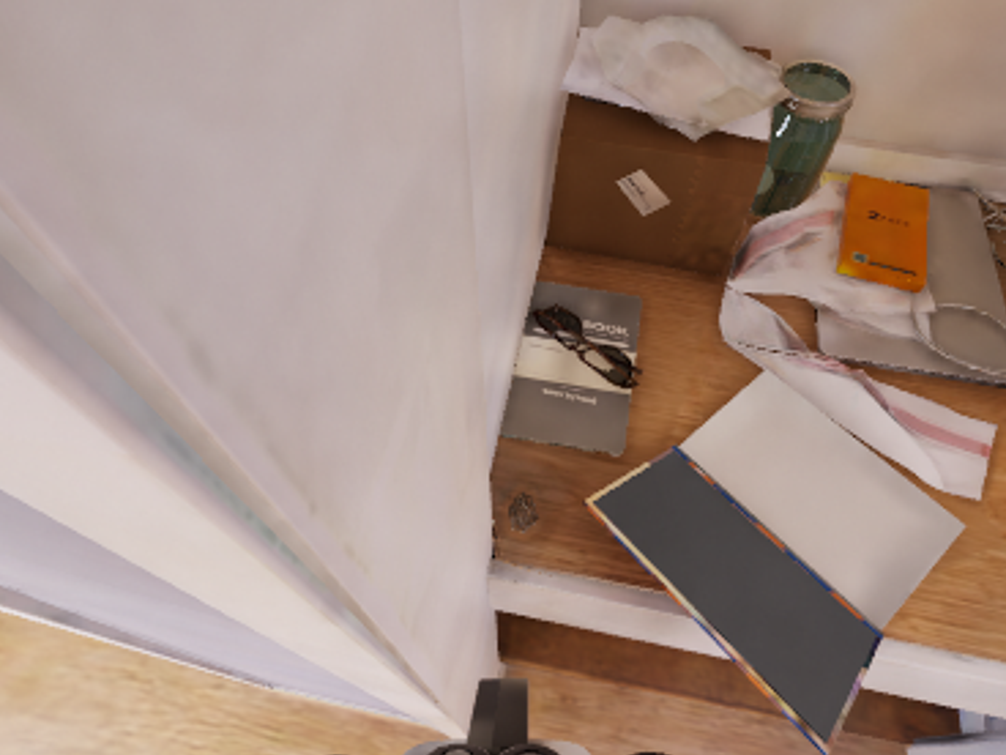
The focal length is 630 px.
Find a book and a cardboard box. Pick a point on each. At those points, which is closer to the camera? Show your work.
Book: at (742, 504), depth ≈ 58.3 cm
Cardboard box: at (602, 154), depth ≈ 65.4 cm
Compare the depths: 58.3 < 65.4
Closer: book
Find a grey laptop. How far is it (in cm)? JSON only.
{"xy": [977, 335], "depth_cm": 70.8}
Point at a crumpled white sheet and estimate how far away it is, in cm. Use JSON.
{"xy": [919, 430], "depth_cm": 64.2}
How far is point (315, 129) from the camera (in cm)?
11.7
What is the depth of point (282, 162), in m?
0.11
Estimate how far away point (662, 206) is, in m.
0.69
